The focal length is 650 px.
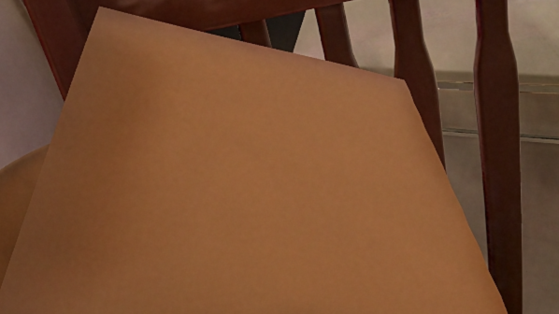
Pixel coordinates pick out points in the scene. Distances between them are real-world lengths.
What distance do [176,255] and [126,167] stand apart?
2.4cm

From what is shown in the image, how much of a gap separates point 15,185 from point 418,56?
25.8 centimetres

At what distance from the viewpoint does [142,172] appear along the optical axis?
13.7cm

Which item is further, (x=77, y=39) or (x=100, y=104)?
(x=77, y=39)

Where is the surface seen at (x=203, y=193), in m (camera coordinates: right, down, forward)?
(-0.017, 0.008, 0.140)

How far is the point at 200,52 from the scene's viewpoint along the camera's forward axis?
0.621 ft

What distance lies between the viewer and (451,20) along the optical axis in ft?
1.89

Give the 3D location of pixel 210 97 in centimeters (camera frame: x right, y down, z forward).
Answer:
(-1.8, -1.6, 17.2)

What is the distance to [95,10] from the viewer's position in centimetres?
43.2

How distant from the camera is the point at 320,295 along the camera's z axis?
0.13 meters

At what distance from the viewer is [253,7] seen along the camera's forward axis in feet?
1.37

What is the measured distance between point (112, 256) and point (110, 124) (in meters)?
0.04

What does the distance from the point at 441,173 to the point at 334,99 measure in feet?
0.13

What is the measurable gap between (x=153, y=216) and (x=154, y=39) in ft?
0.24

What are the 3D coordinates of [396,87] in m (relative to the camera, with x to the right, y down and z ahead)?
(0.041, -0.025, 0.232)

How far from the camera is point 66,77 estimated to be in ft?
1.48

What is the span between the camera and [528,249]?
25.80 inches

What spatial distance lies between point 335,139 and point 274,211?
0.144 feet

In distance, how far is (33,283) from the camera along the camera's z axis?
0.11 m
